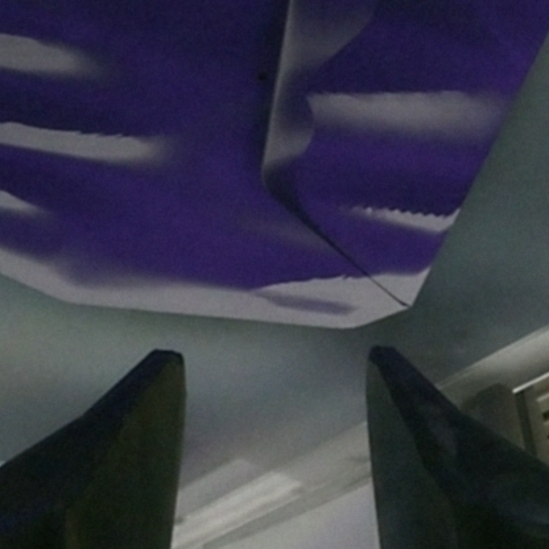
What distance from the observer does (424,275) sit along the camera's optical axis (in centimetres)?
24.7

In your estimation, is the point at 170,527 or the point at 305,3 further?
the point at 305,3

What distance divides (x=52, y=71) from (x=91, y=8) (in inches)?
0.80

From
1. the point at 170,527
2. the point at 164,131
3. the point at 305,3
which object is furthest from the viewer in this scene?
the point at 164,131

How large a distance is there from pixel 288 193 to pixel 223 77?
0.038m

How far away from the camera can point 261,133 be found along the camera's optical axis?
201mm

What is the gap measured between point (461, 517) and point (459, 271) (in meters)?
0.184

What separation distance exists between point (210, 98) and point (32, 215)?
0.209ft

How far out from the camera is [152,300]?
0.830 feet

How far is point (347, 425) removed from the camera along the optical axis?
0.328m

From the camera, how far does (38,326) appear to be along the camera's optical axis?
0.273 meters

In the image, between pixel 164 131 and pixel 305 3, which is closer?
pixel 305 3

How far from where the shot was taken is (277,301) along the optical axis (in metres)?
0.252

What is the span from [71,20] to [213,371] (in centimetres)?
15.0

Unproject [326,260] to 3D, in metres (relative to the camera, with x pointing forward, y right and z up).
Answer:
(0.236, 0.015, 0.004)

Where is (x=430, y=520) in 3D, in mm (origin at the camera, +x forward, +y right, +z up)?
(88, 18, -28)

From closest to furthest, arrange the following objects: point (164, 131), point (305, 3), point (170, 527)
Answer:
point (170, 527)
point (305, 3)
point (164, 131)

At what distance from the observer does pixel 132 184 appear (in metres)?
0.214

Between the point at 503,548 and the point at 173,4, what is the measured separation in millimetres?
139

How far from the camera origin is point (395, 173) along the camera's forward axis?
211 millimetres

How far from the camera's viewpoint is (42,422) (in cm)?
32.2

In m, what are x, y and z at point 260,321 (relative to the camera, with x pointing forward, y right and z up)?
(0.272, -0.005, -0.016)

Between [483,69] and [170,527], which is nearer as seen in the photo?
[170,527]
